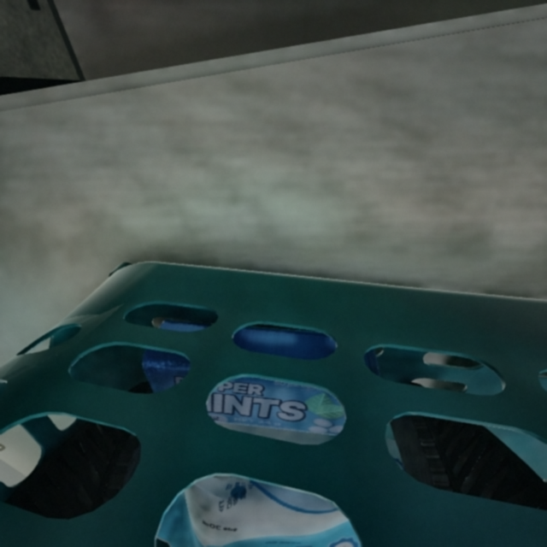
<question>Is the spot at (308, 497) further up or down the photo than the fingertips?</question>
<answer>down</answer>
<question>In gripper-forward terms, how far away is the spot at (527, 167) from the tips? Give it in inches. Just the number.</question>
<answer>0.5</answer>
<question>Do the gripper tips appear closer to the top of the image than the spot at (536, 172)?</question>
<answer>no</answer>
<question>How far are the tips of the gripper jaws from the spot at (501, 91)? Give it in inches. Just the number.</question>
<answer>4.8</answer>
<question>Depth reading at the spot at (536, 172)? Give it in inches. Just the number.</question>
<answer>2.9</answer>
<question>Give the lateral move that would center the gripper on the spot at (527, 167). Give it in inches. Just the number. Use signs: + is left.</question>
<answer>-2.7</answer>
